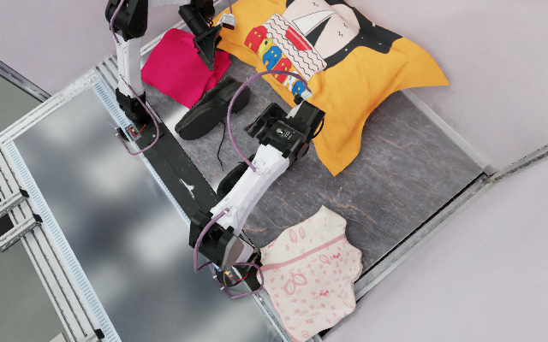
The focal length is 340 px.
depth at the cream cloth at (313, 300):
0.952 metres
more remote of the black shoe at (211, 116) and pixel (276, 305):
the black shoe at (211, 116)
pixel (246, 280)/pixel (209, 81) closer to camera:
pixel (246, 280)
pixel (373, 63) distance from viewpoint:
0.998 metres
